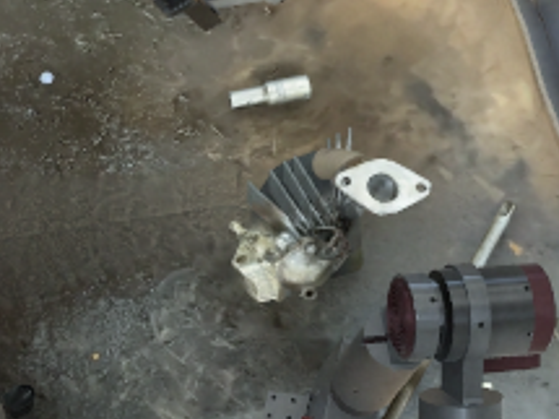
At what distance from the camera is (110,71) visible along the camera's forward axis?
105.40 inches

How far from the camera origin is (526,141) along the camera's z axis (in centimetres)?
262.8

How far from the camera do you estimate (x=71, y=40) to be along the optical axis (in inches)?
106.29

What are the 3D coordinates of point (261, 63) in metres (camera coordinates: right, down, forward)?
(-0.017, -0.138, 2.683)

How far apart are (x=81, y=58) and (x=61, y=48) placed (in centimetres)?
2.4

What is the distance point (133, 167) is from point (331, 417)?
54.7cm

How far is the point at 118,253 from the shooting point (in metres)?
2.551

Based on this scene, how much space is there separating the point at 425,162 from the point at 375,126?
0.203 feet

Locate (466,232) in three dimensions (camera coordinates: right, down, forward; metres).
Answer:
(0.170, 0.021, 2.566)

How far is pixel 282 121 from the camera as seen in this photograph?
264.2 cm

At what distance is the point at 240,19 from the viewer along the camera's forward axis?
8.910 ft

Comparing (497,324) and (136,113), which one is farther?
(136,113)

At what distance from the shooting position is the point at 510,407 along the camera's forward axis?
2455mm

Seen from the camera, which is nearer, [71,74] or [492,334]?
[492,334]

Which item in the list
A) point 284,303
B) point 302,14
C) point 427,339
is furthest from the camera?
point 302,14

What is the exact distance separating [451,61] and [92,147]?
35.3cm

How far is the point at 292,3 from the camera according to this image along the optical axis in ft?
8.949

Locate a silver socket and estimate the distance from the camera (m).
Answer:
(297, 89), 2.639 m
